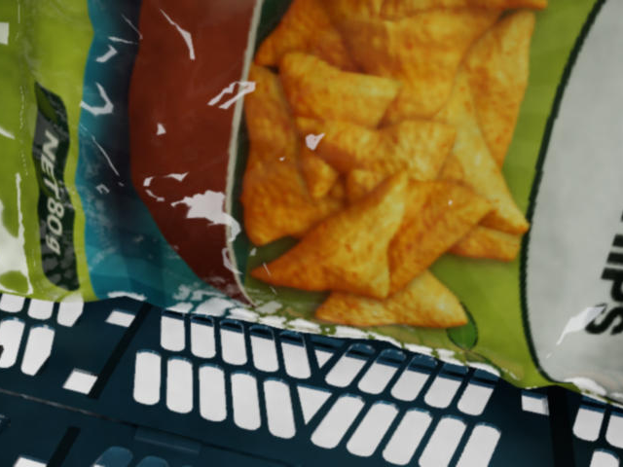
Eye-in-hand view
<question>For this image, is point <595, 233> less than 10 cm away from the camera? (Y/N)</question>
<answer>N</answer>
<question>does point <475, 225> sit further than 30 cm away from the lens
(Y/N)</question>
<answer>N</answer>
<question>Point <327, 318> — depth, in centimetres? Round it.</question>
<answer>about 20 cm</answer>
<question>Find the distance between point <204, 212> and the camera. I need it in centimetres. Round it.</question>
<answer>about 18 cm</answer>
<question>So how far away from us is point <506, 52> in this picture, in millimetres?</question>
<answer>about 162 mm</answer>
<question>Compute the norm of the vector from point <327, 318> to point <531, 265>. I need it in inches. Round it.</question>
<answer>about 2 in</answer>
